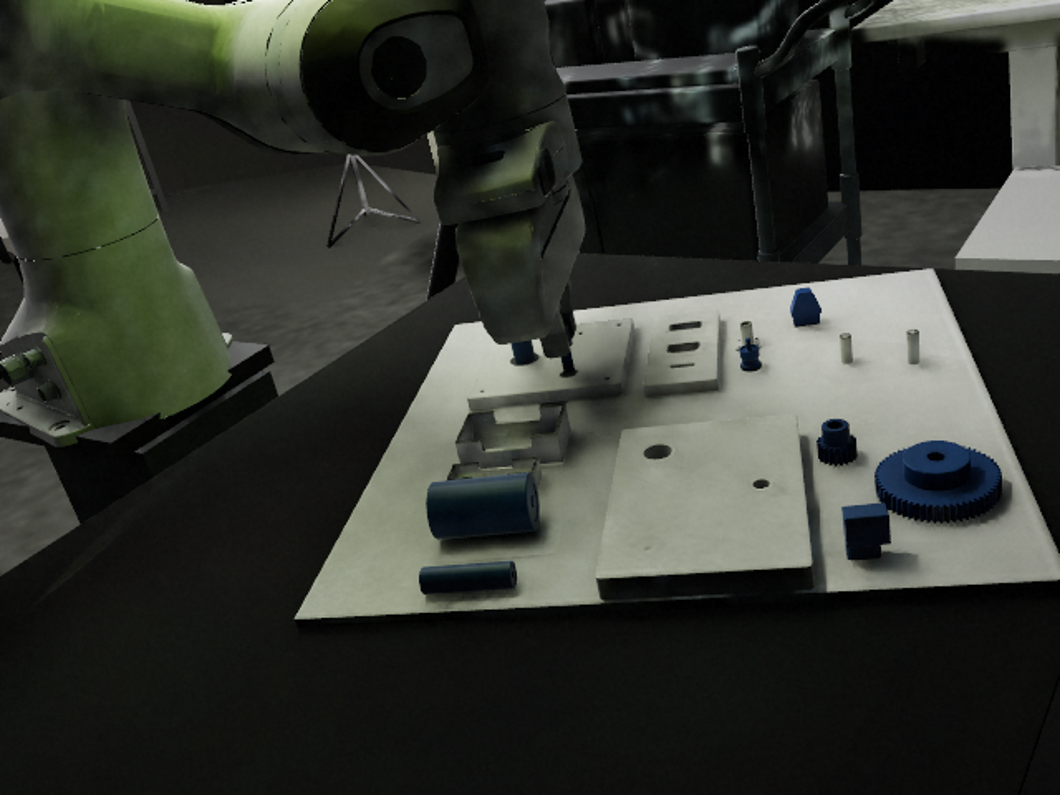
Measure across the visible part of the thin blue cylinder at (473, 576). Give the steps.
Physical size ≈ 5.2 cm
Endpoints: (419, 580), (516, 574)
Apparent size = √((516 - 419)² + (580 - 574)²) = 97 px
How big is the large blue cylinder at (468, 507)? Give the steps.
Physical size ≈ 6.4 cm
Endpoints: (427, 512), (539, 500)
Apparent size = √((539 - 427)² + (512 - 500)²) = 113 px
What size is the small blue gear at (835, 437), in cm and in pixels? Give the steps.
Physical size ≈ 2.5 cm
Endpoints: (833, 419), (838, 463)
Apparent size = √((838 - 833)² + (463 - 419)²) = 44 px
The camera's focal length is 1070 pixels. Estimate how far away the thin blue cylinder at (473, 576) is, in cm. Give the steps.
Depth = focal length · physical size / apparent size = 1070 · 5.2 / 97 = 57.4 cm
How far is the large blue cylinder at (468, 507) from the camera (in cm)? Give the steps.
Depth = focal length · physical size / apparent size = 1070 · 6.4 / 113 = 60.6 cm
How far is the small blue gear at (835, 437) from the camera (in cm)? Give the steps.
Depth = focal length · physical size / apparent size = 1070 · 2.5 / 44 = 60.8 cm
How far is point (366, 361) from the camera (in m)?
0.892
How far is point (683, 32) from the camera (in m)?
1.763
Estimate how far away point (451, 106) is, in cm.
60.5
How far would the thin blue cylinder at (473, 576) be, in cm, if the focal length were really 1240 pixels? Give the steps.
Depth = focal length · physical size / apparent size = 1240 · 5.2 / 97 = 66.5 cm
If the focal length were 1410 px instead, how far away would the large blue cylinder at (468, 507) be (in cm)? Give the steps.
Depth = focal length · physical size / apparent size = 1410 · 6.4 / 113 = 79.9 cm
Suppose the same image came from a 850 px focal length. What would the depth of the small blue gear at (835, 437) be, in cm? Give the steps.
Depth = focal length · physical size / apparent size = 850 · 2.5 / 44 = 48.3 cm
